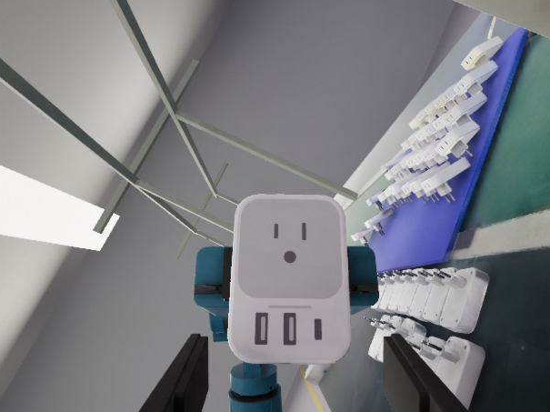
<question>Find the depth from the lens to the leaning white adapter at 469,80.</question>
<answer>about 795mm</answer>
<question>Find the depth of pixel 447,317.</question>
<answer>about 539mm</answer>
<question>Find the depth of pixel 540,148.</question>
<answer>about 547mm</answer>
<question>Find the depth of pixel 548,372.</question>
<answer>about 360mm</answer>
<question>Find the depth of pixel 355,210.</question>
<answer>about 2086mm</answer>
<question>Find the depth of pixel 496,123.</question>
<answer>about 712mm</answer>
